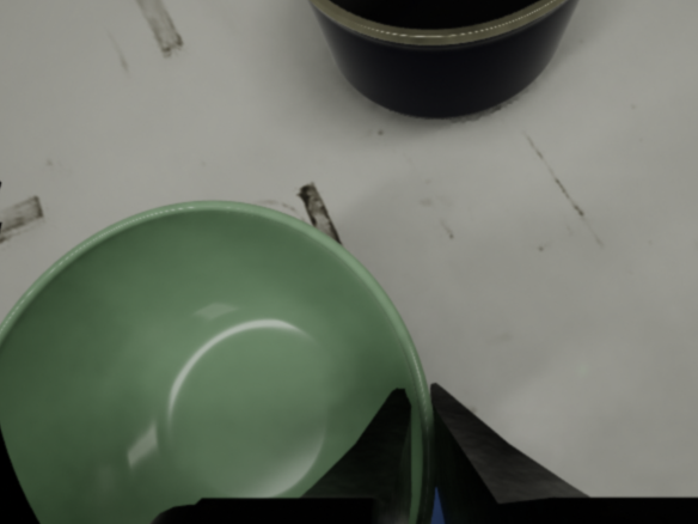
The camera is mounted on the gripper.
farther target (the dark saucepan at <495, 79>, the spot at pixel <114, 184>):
The spot at pixel <114, 184>
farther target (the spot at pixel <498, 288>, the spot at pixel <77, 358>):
The spot at pixel <498, 288>
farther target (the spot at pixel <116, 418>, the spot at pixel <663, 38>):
The spot at pixel <663, 38>
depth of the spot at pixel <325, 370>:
16.9 centimeters
